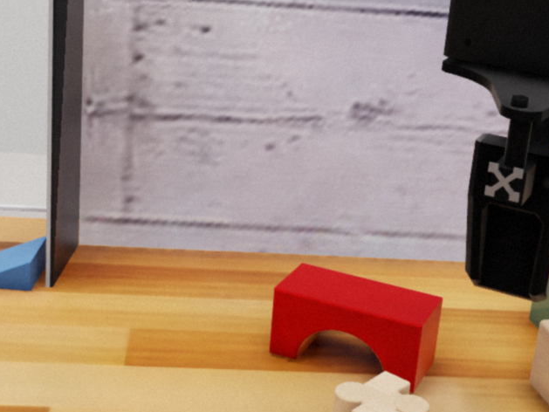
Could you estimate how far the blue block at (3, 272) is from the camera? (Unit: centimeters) 44.9
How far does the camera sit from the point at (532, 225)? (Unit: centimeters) 31.9
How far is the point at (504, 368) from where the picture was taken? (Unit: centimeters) 41.8
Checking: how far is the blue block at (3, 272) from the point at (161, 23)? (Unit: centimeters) 12.9
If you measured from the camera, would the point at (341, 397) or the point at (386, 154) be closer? point at (341, 397)
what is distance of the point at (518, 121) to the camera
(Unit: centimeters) 29.2
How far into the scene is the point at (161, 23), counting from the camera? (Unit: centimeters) 46.6
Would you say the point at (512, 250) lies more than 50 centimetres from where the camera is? no
